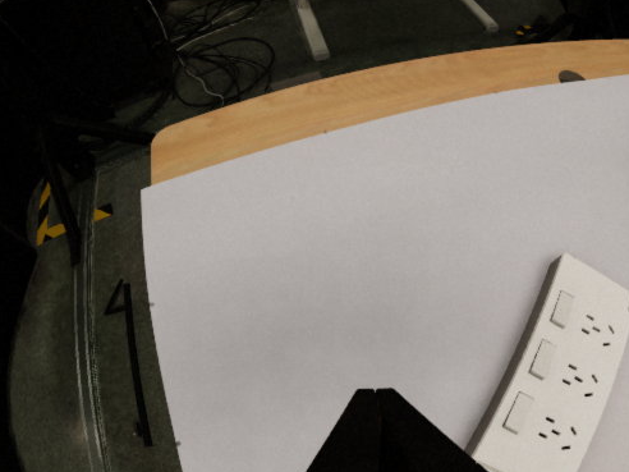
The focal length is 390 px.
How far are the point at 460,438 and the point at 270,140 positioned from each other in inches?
13.47

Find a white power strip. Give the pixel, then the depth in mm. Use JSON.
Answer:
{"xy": [561, 394], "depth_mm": 229}

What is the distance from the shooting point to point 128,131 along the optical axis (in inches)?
46.83

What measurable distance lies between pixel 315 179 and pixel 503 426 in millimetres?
264

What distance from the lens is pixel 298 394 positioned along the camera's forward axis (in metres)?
0.280

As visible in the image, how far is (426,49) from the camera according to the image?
1370 millimetres

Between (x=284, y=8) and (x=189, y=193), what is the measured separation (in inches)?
62.63

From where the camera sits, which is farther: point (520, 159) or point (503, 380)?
point (520, 159)

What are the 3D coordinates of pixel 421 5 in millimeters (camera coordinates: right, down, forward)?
(474, -1057, 1514)

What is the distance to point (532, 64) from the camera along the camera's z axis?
0.432 metres

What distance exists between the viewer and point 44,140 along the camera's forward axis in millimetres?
993

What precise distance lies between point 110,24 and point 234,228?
3.913 ft

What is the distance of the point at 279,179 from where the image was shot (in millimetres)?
364

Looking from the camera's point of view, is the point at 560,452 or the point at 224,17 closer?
the point at 560,452

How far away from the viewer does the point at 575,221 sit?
31.2cm

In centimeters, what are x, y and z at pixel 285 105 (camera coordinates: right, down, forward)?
(-3.4, -15.1, 43.3)

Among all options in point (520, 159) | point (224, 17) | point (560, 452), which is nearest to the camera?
point (560, 452)

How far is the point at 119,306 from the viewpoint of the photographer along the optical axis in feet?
3.432
